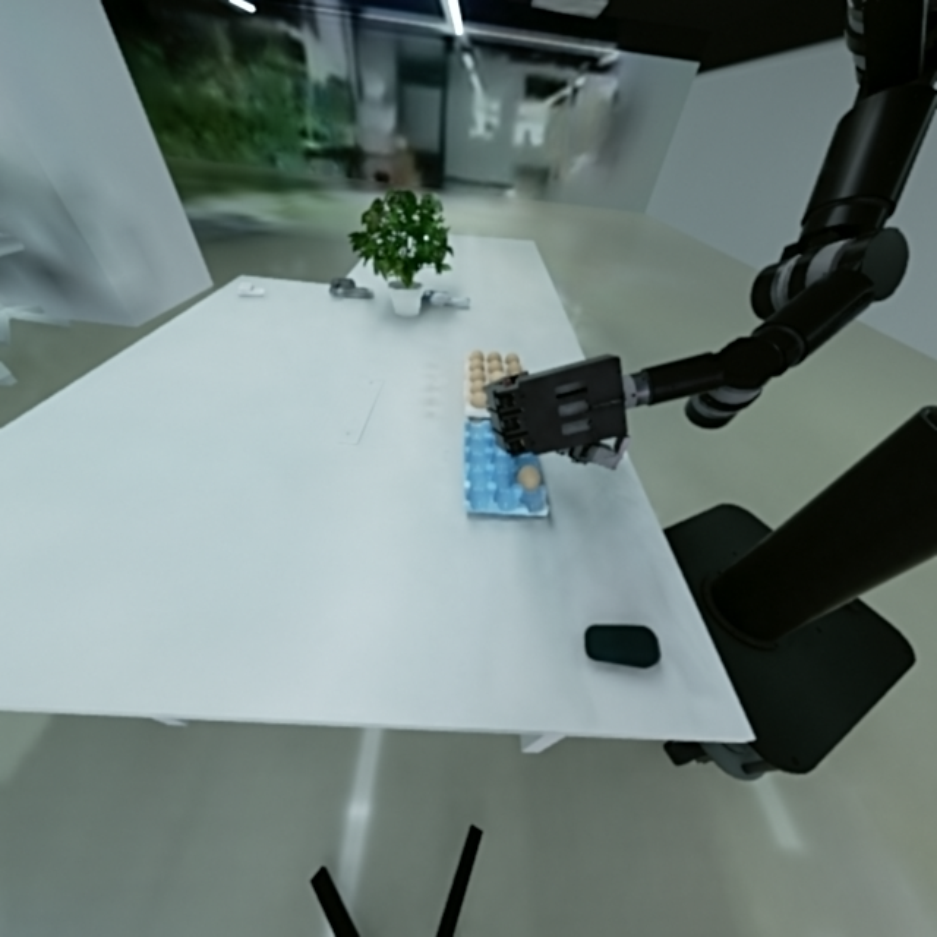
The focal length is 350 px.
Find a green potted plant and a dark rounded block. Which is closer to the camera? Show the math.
Green potted plant: pixel (407, 297), depth: about 114.1 cm
Dark rounded block: pixel (605, 640), depth: about 43.9 cm
Compare the depths: 43.9 < 114.1
Closer: dark rounded block
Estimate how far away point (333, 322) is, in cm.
110.4
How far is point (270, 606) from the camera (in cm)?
46.5
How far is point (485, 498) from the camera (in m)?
0.617
